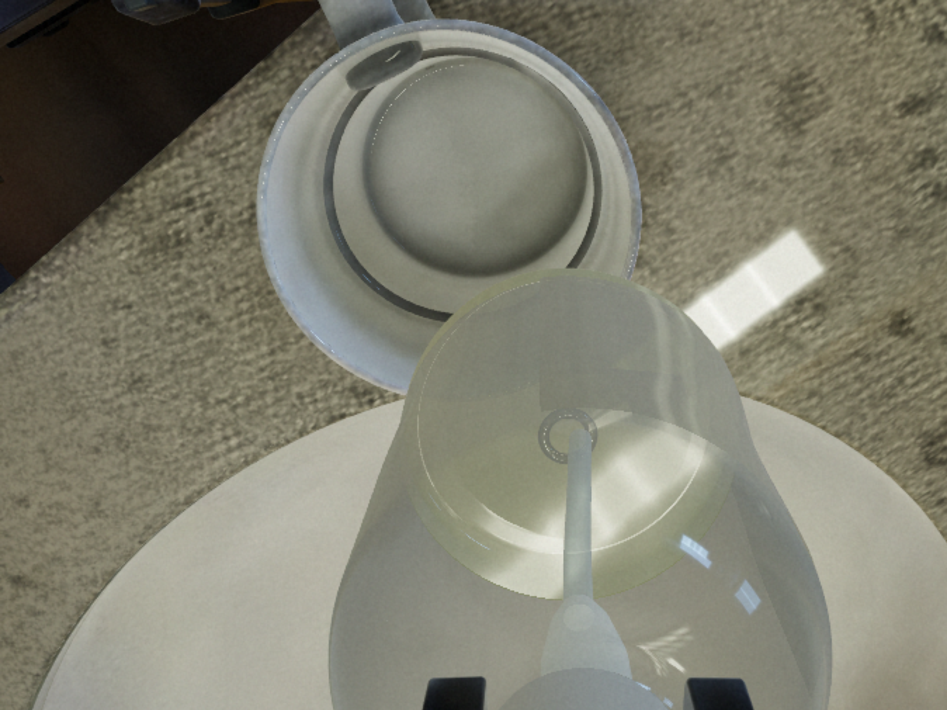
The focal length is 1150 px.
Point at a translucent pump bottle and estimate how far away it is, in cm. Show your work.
Position in the image: (513, 511)
Opposite edges: (355, 541), (800, 533)
Size in the image = sqrt((800 - 355)^2 + (541 - 533)^2) = 445 px
True size ≈ 6.1 cm
Depth = focal length * true size / size in the image = 1150 * 6.1 / 445 = 15.8 cm
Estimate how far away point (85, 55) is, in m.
1.224
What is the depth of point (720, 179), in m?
0.376
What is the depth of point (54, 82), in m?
1.233
